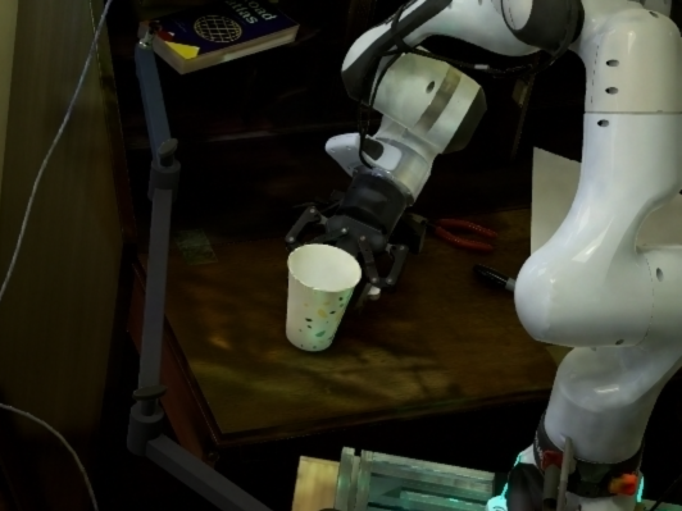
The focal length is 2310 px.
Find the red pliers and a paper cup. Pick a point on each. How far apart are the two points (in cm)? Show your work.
Red pliers: at (433, 227), depth ≈ 305.7 cm
Paper cup: at (323, 305), depth ≈ 278.2 cm
Difference across the image ≈ 18.0 cm
Depth difference = 305.7 - 278.2 = 27.5 cm
Distance = √(difference across the image² + depth difference²) = √(18.0² + 27.5²) = 32.9 cm
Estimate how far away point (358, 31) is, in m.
3.155
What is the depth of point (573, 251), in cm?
241.3
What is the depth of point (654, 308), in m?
2.419
